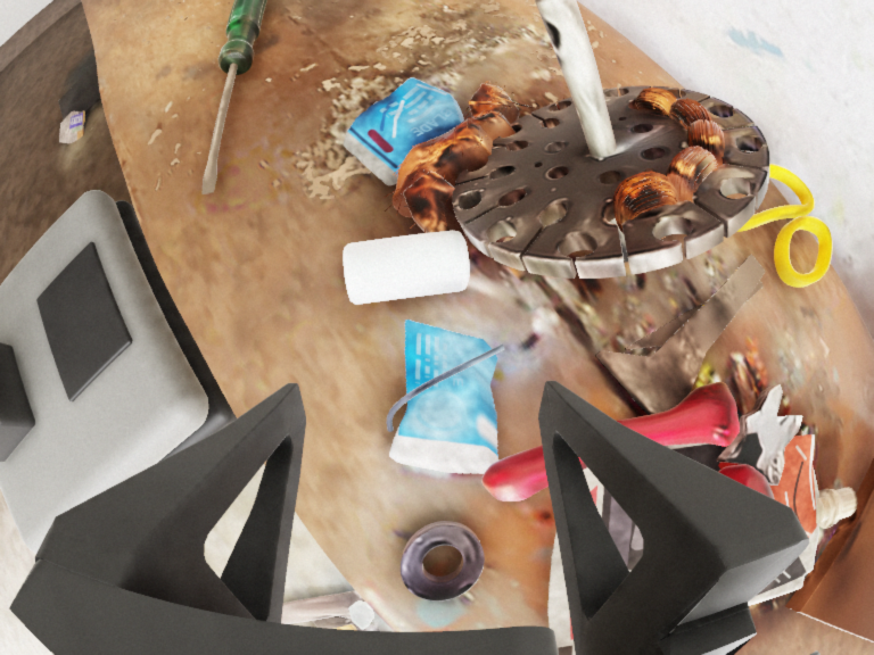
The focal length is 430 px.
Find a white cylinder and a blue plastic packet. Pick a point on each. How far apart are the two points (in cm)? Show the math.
White cylinder: at (414, 253), depth: about 17.6 cm
Blue plastic packet: at (454, 405), depth: about 17.9 cm
Difference across the image: about 6.6 cm
Depth difference = 17.9 - 17.6 = 0.3 cm
Total distance = sqrt(difference across the image^2 + depth difference^2) = sqrt(6.6^2 + 0.3^2) = 6.6 cm
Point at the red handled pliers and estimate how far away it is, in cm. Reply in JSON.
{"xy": [763, 448], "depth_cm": 17.0}
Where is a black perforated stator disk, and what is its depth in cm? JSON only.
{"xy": [607, 154], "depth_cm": 15.9}
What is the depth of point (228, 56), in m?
0.21
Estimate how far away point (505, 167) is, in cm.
18.8
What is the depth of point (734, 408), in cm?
16.8
